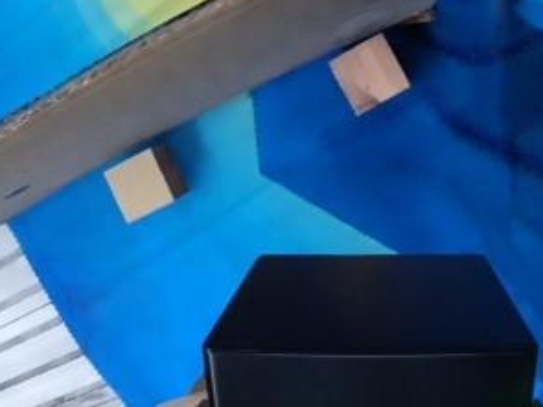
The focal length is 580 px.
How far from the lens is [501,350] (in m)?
0.12

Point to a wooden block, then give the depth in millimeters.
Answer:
(157, 175), 483 millimeters

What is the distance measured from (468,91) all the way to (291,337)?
0.41m

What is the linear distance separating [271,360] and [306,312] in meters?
0.02

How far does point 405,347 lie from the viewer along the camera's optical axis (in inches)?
4.73

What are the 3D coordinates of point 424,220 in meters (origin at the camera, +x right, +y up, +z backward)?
(0.137, -0.015, -0.507)

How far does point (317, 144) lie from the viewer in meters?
0.51

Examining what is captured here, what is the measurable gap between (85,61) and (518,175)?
413 mm

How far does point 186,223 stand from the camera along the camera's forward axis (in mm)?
537

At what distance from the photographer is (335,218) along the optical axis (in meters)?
0.52

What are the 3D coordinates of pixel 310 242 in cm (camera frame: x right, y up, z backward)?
(3.5, -3.5, -52.5)

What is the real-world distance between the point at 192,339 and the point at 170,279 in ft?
0.21

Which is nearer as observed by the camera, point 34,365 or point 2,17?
point 2,17

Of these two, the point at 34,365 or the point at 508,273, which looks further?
the point at 34,365

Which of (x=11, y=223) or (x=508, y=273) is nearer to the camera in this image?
(x=508, y=273)

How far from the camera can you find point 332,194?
514mm

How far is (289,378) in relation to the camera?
12.4 centimetres

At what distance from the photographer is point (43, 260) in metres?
0.56
